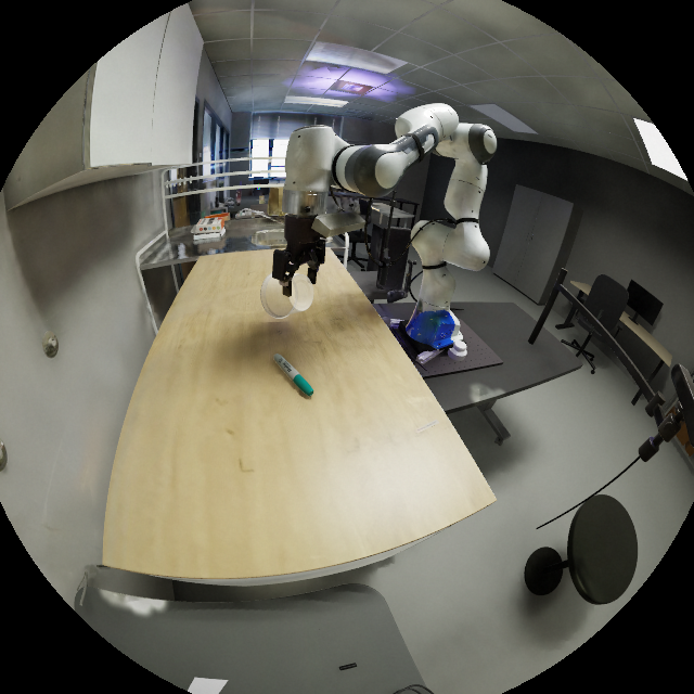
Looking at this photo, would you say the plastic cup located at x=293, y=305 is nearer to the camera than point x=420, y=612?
Yes

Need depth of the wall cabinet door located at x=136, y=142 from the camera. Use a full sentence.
In this image, the depth of the wall cabinet door located at x=136, y=142 is roughly 38.3 cm.

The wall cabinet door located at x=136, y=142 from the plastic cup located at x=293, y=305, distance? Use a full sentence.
The wall cabinet door located at x=136, y=142 and the plastic cup located at x=293, y=305 are 67.2 cm apart.

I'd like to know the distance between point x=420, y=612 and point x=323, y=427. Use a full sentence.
The 3D distance between point x=420, y=612 and point x=323, y=427 comes to 110.6 cm.

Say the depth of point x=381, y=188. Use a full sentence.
The camera is separated from point x=381, y=188 by 38.7 cm.

